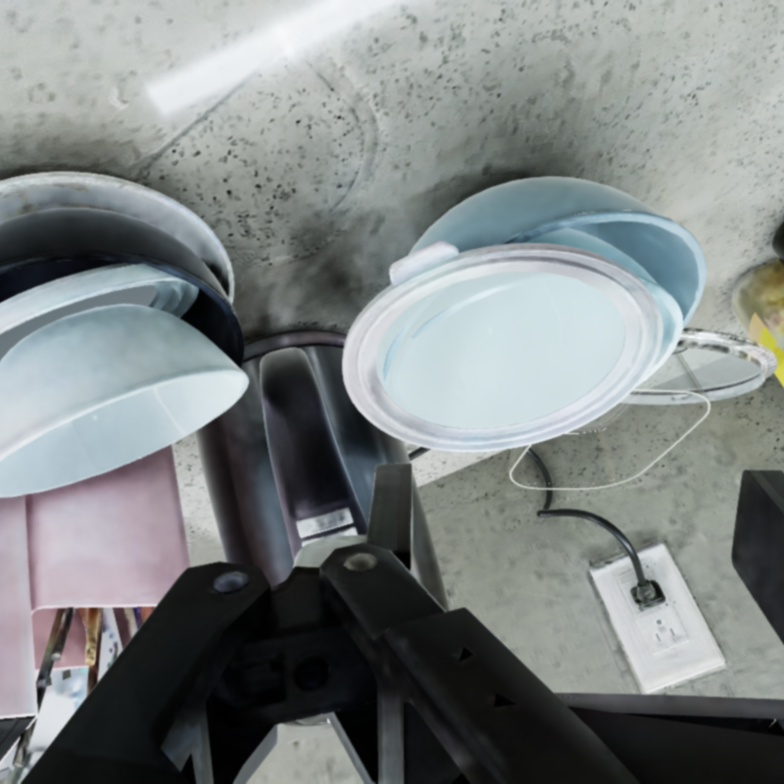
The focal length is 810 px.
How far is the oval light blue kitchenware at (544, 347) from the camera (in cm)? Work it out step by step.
True span ~ 19.0 cm
Edges: (345, 344), (659, 350)
Apparent span = sqrt((659 - 345)**2 + (350 - 344)**2) = 314 px
Depth = focal length * true span / apparent span = 810 * 19.0 / 314 = 49.0 cm
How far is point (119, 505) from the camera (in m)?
0.510
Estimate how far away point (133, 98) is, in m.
0.406
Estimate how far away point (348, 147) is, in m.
0.468
